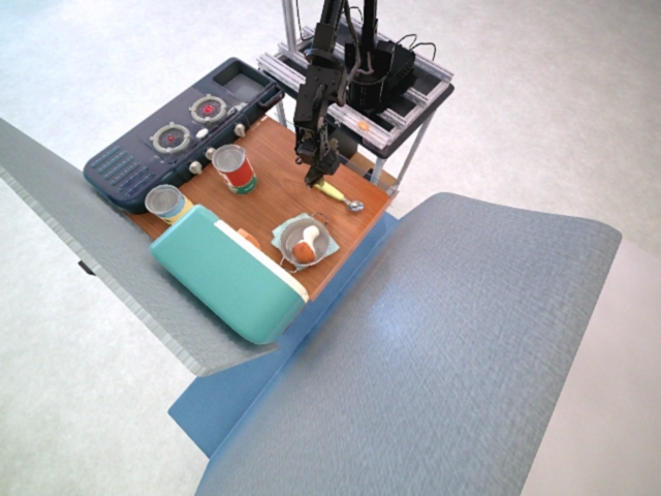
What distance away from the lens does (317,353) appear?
0.440 m

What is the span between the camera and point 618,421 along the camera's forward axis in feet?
1.263

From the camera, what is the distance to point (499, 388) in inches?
11.30

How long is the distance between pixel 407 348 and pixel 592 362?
33.8 centimetres

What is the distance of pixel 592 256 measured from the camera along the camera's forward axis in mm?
331

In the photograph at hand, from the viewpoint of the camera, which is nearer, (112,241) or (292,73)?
(112,241)

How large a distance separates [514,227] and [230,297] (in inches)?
18.46

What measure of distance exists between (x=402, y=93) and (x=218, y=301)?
678 mm

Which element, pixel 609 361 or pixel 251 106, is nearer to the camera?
pixel 609 361

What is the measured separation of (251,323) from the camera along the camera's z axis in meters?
0.308

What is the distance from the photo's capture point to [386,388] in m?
0.350

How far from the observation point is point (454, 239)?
17.87 inches

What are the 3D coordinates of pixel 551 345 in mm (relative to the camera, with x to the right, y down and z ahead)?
(269, 119, 292)

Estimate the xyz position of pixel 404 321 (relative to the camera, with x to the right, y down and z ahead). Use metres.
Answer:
(0.123, 0.123, 0.399)

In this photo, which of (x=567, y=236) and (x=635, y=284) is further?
(x=635, y=284)

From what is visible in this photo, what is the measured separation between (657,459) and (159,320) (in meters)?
0.725

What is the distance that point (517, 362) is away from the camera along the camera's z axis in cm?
29.4
